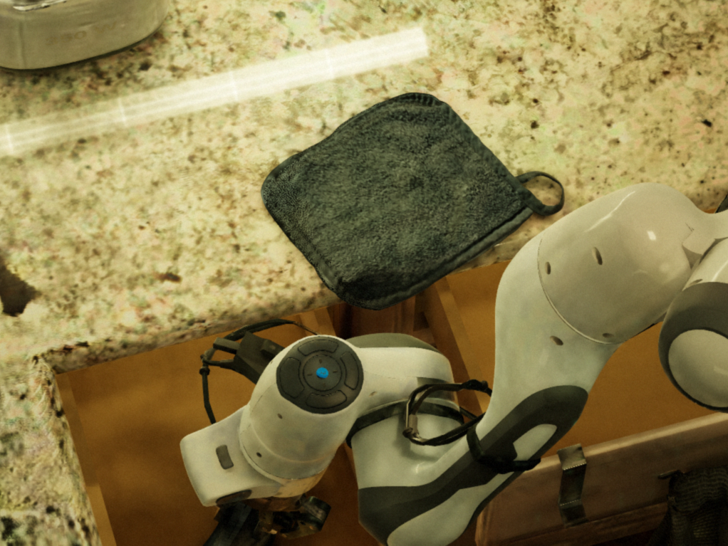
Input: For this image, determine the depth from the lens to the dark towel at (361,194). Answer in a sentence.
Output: That's 8.6 feet.
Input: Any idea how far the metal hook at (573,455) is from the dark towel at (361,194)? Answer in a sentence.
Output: My estimate is 1.1 feet.
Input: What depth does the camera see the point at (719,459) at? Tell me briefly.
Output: Depth: 8.6 feet.
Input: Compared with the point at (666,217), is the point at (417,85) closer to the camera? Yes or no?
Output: no
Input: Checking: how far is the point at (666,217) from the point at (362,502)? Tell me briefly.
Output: Best guess: 1.3 feet.
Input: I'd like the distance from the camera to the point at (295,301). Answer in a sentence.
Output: I'd say 8.4 feet.
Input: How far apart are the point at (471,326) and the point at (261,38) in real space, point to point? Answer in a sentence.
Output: I'd say 1.2 feet.
